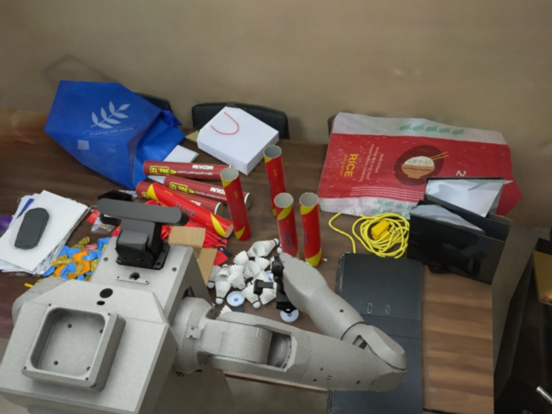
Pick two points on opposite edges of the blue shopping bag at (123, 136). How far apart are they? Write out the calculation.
Real span: about 50.3 cm
Edges: (54, 98), (164, 158)
Apparent span = sqrt((164 - 54)^2 + (158 - 98)^2) = 125 px
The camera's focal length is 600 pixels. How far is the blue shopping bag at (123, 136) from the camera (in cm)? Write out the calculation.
Distance from the camera = focal length * real span / apparent span = 600 * 50.3 / 125 = 241.4 cm
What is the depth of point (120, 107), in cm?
234.7
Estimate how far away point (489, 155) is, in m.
2.339
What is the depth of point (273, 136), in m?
2.390
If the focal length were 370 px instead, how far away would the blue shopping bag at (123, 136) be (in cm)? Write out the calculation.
Distance from the camera = focal length * real span / apparent span = 370 * 50.3 / 125 = 148.9 cm
